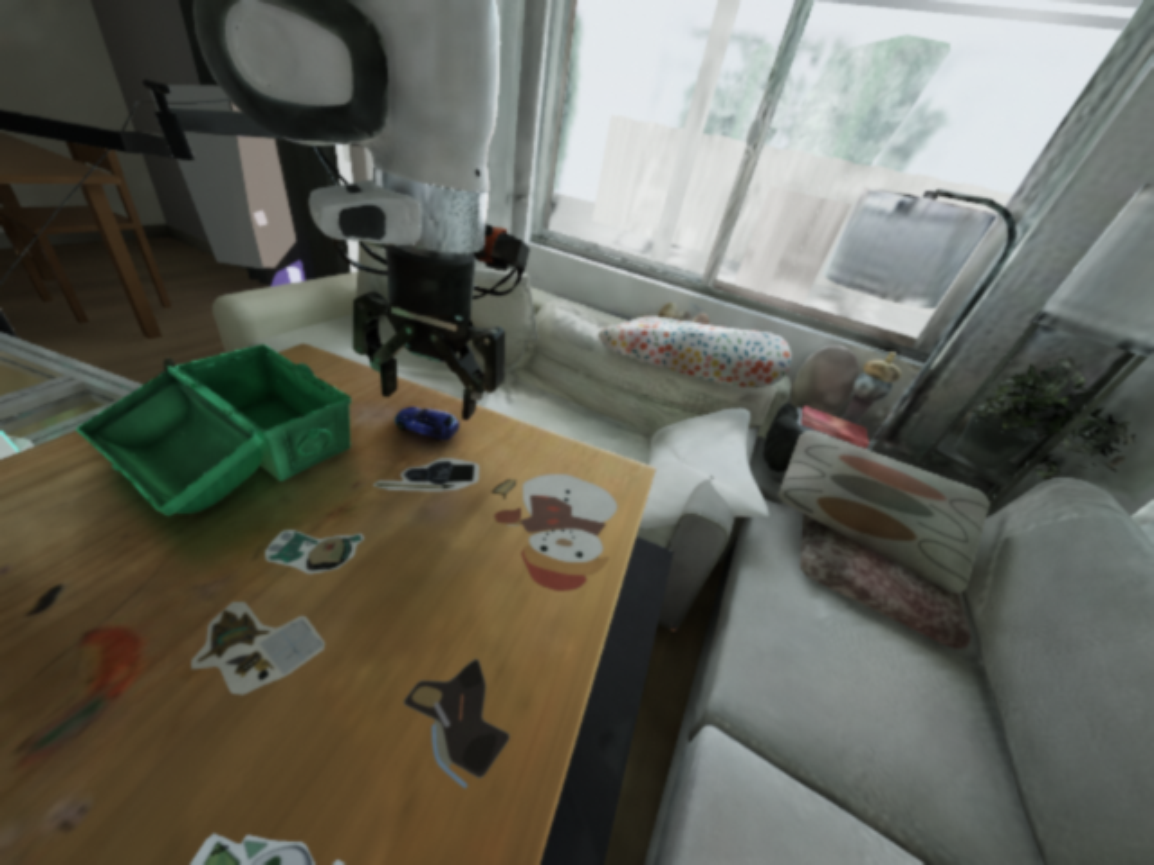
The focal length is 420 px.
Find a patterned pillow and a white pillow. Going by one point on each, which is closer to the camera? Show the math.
Patterned pillow: pixel (666, 350), depth ≈ 156.0 cm
White pillow: pixel (678, 451), depth ≈ 137.3 cm
Compare the depths: 137.3 < 156.0
Answer: white pillow
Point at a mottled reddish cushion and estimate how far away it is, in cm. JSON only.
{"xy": [909, 602], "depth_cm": 99.8}
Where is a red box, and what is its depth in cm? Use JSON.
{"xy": [833, 429], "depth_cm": 154.9}
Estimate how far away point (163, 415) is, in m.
0.384
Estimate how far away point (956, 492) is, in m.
1.109
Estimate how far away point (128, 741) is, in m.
0.221
